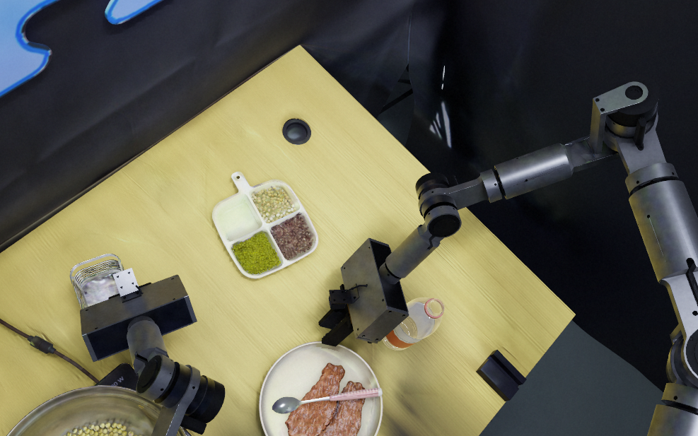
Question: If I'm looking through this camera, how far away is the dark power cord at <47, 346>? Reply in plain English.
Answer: I'd estimate 100.9 cm.

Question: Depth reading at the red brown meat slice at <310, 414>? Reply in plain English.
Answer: 107.6 cm from the camera.

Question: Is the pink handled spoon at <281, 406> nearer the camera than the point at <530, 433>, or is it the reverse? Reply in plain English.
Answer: Closer: the pink handled spoon at <281, 406>

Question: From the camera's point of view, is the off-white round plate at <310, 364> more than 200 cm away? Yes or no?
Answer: No

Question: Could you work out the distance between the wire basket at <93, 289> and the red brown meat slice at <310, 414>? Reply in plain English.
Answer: I get 42.0 cm.

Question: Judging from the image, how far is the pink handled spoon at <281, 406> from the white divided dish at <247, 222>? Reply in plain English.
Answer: Estimated: 34.3 cm.

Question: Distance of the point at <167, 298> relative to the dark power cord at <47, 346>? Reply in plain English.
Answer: Looks like 29.0 cm.

